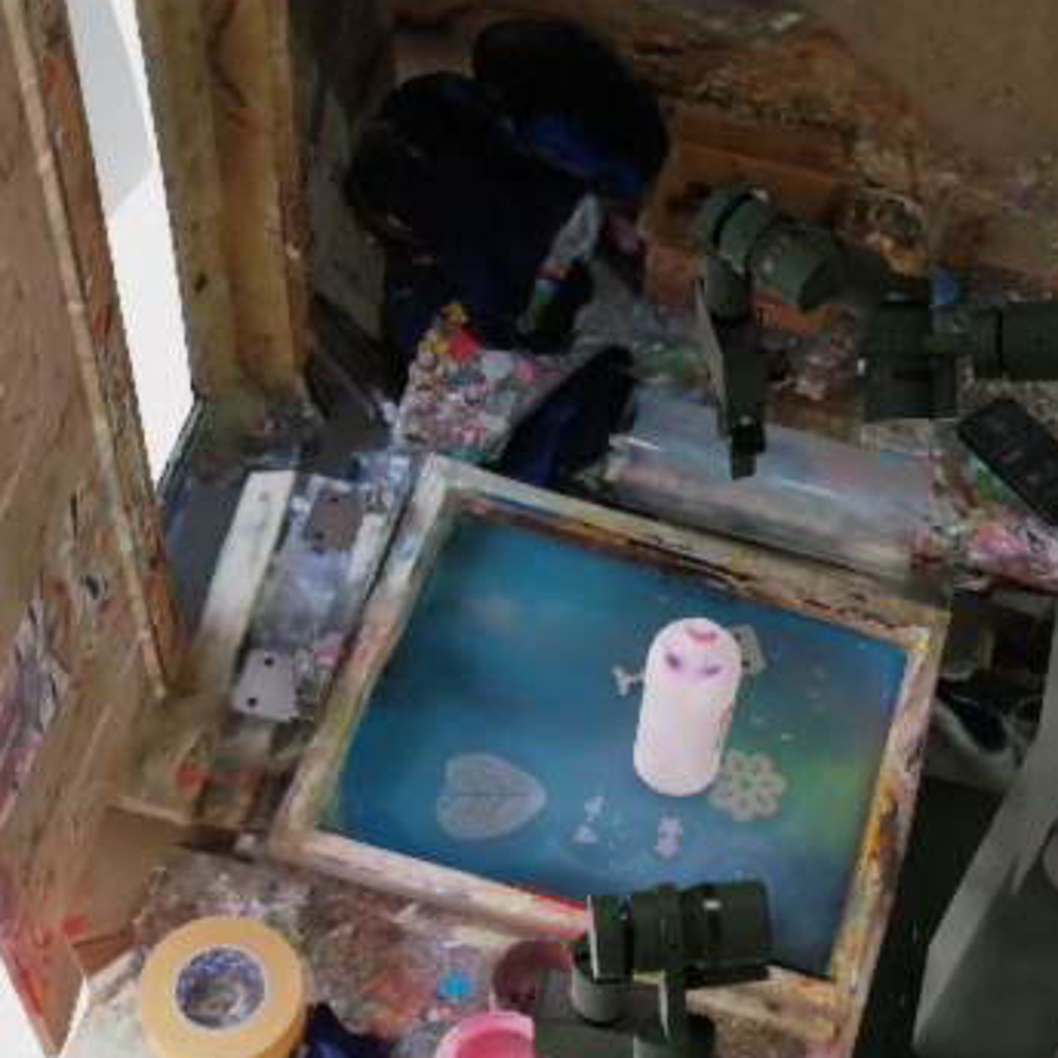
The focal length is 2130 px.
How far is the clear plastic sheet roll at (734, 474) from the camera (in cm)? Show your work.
Physical size ~ 30.8 cm
Opposite edges: (627, 446), (922, 523)
Size in pixels = sqrt((922 - 627)**2 + (523 - 446)**2) = 305 px
Depth = focal length * physical size / size in pixels = 2130 * 30.8 / 305 = 215.1 cm
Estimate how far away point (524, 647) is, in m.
2.097
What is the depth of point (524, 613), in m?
2.117
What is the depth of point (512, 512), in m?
2.157
